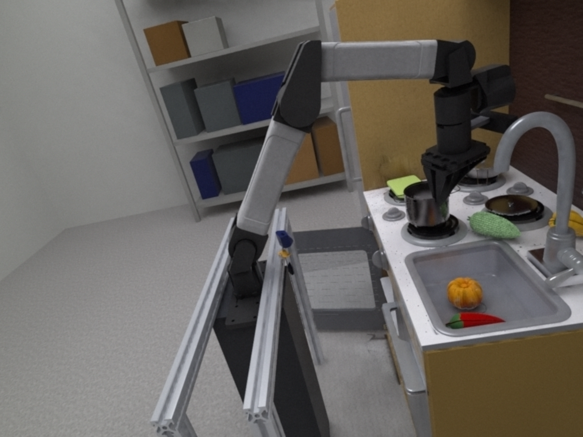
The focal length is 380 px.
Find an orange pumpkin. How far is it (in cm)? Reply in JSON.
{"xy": [461, 291], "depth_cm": 64.8}
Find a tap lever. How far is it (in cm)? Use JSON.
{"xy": [562, 275], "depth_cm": 55.1}
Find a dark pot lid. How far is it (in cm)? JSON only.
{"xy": [515, 208], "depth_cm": 76.0}
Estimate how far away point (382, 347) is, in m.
1.21
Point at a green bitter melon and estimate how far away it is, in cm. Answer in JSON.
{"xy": [480, 224], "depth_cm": 72.2}
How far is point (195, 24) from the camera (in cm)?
209.2
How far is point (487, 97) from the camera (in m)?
0.62
